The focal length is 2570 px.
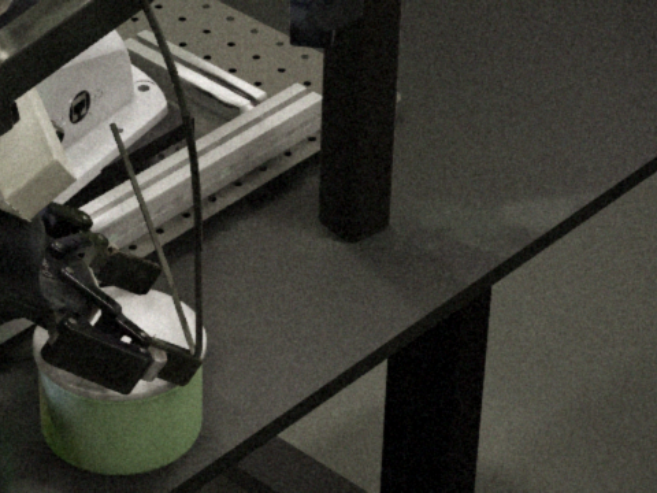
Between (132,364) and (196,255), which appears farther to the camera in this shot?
(132,364)

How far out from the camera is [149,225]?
1567 mm

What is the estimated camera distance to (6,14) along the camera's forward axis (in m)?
1.616

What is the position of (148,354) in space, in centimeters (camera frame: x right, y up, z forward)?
(-10.2, -6.1, 145.7)

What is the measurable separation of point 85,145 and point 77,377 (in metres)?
0.259

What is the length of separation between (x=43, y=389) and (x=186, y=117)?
376mm

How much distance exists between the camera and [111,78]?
1.734 meters

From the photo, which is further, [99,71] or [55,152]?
[99,71]

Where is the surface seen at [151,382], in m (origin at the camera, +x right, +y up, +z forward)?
(-0.104, -0.080, 1.509)

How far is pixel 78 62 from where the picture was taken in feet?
5.549

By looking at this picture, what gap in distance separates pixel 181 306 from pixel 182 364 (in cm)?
4.1

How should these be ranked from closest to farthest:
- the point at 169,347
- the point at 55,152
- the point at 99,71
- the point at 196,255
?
the point at 196,255
the point at 55,152
the point at 169,347
the point at 99,71

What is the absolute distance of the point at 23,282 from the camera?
1442mm

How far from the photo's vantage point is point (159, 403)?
1518 millimetres

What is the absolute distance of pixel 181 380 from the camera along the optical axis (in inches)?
59.16

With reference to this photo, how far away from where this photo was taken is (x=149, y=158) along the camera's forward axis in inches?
68.95

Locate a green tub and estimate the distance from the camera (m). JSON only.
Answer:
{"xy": [167, 415], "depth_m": 1.528}

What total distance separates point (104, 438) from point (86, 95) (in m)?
0.289
